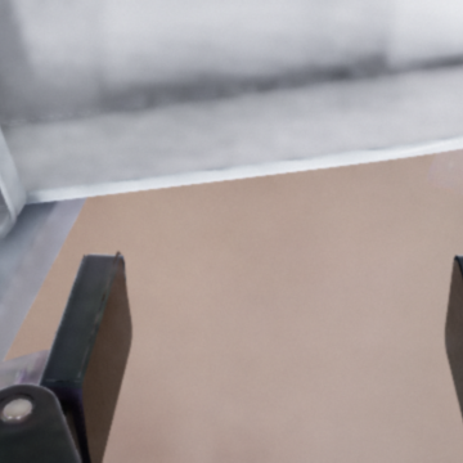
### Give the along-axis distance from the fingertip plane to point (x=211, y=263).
24.1 centimetres

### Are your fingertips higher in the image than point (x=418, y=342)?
yes

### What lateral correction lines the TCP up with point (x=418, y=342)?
right: 7.6 centimetres

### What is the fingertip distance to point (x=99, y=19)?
17.2 centimetres

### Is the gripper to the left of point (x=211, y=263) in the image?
no

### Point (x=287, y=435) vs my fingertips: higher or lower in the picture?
lower

